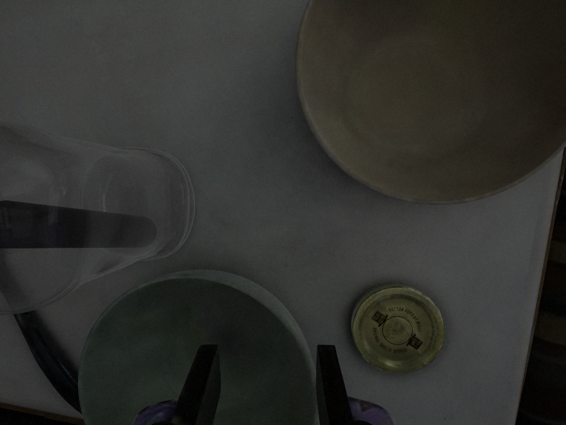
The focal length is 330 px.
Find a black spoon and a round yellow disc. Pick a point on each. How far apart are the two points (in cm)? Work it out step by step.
Black spoon: at (33, 337), depth: about 27.7 cm
Round yellow disc: at (414, 328), depth: about 24.2 cm
Offset across the image: about 30.3 cm
Depth offset = 27.7 - 24.2 = 3.5 cm
Total distance = sqrt(offset across the image^2 + depth offset^2) = sqrt(30.3^2 + 3.5^2) = 30.5 cm
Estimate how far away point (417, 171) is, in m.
0.224
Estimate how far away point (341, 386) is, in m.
0.105
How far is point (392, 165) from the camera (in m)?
0.231
